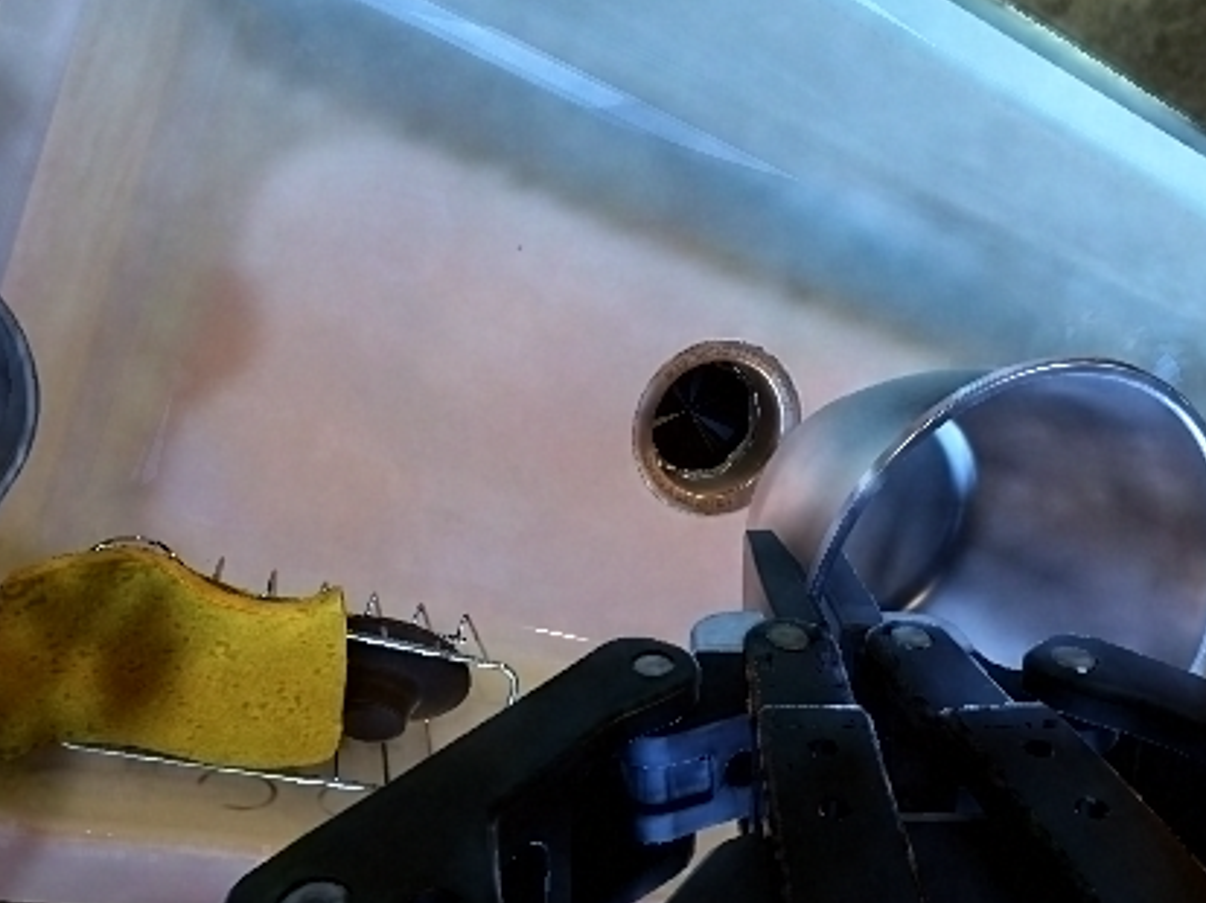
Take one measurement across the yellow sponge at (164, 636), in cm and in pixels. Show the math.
Actual span ≈ 7.6 cm
Opposite edges: (160, 751), (167, 557)
Span in pixels = √((167 - 160)² + (751 - 557)²) = 194 px
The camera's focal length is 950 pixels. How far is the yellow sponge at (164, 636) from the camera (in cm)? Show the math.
Distance = focal length · actual span / span in pixels = 950 · 7.6 / 194 = 37.2 cm
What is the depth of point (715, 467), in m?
0.647
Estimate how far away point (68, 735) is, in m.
0.348
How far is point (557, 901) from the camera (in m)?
0.101
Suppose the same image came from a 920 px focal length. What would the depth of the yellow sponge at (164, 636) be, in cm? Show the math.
Distance = focal length · actual span / span in pixels = 920 · 7.6 / 194 = 36.0 cm
